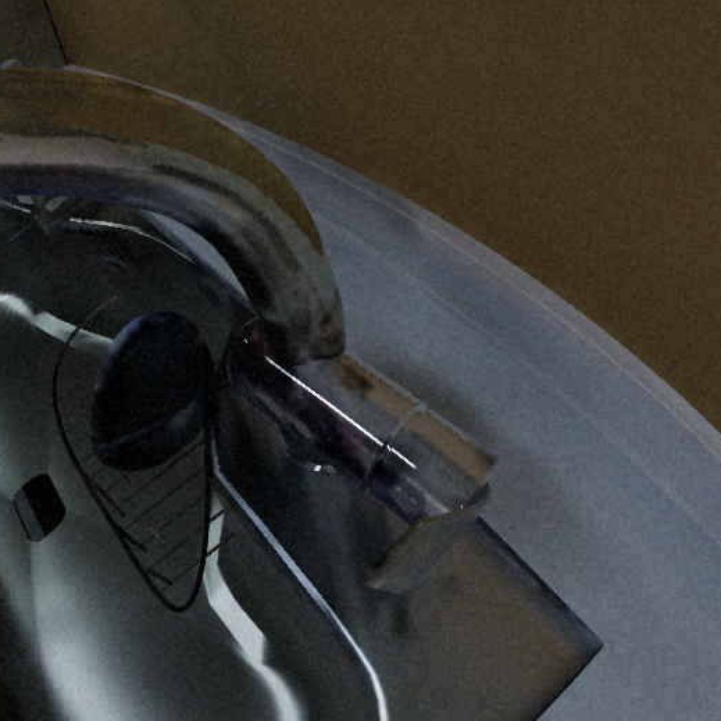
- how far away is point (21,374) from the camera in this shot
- about 56.7 cm
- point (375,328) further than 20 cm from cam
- yep
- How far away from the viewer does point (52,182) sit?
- about 9.4 cm
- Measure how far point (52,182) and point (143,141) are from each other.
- about 2.2 cm
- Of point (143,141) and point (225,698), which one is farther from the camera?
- point (225,698)
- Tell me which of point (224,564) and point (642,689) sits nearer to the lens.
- point (642,689)
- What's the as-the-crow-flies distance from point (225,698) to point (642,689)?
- about 33.1 cm
